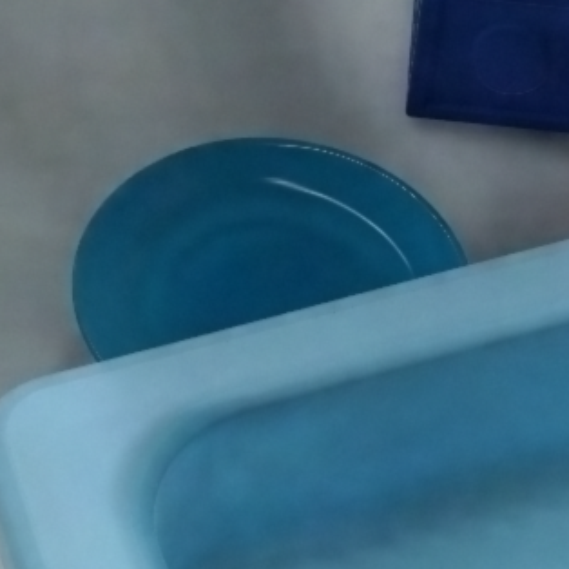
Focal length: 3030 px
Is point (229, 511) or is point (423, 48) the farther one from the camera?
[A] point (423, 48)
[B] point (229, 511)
[A]
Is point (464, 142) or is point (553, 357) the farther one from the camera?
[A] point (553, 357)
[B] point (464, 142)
[B]
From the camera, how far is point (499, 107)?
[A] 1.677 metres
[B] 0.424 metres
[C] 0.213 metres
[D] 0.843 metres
[D]
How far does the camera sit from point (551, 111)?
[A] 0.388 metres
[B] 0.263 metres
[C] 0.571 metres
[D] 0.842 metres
[D]
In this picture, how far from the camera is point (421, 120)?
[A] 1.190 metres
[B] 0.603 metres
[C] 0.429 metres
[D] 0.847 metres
[D]
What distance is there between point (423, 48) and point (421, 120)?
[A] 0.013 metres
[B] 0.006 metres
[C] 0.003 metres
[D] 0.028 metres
[D]
